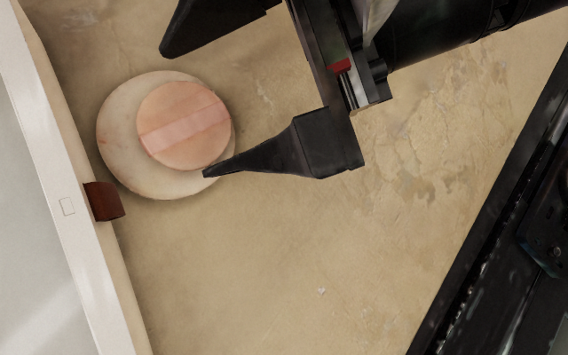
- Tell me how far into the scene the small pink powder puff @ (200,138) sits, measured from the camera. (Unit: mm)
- approximately 232 millimeters
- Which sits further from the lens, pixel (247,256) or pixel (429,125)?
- pixel (429,125)
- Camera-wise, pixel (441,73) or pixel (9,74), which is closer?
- pixel (9,74)
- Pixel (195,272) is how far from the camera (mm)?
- approximately 243 millimeters
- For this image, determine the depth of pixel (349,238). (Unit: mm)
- approximately 289 millimeters
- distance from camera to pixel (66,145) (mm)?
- approximately 160 millimeters
